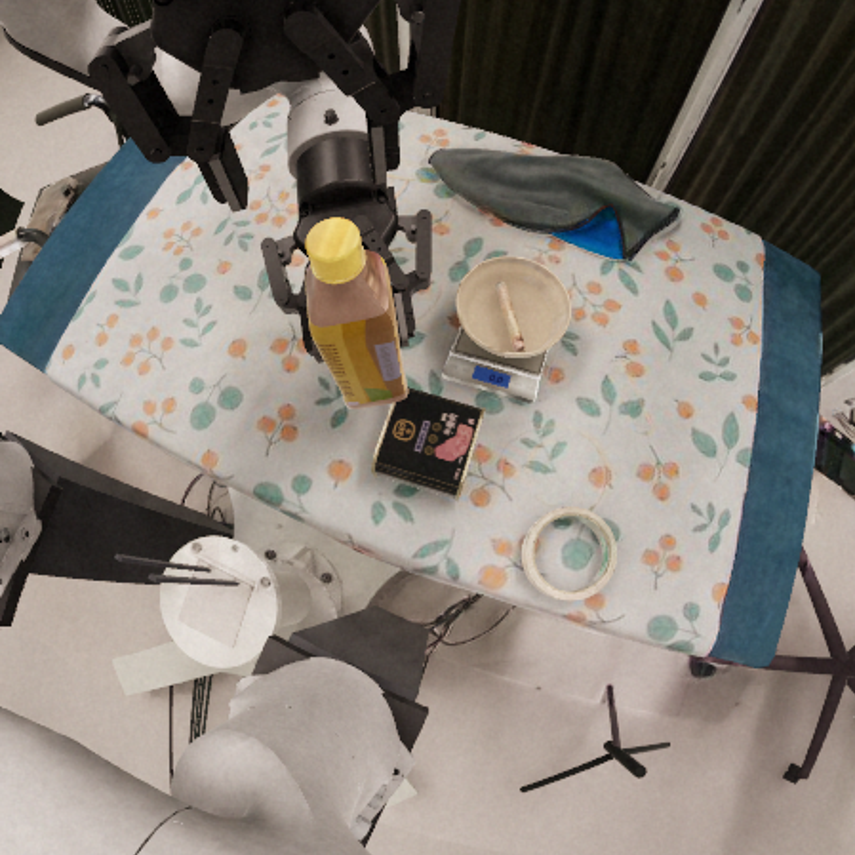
Please check if the black can at (417, 423)'s width goes beyond 13 centimetres. Return a boolean.

false

Q: distance between the bottle at (343, 320) and the black can at (417, 423)? Tell me briefly.

About 19.3 centimetres apart.

Where along the depth axis is the bottle at (343, 320), counting from the camera? Tell me briefly.

It's roughly 29.4 centimetres from the lens.

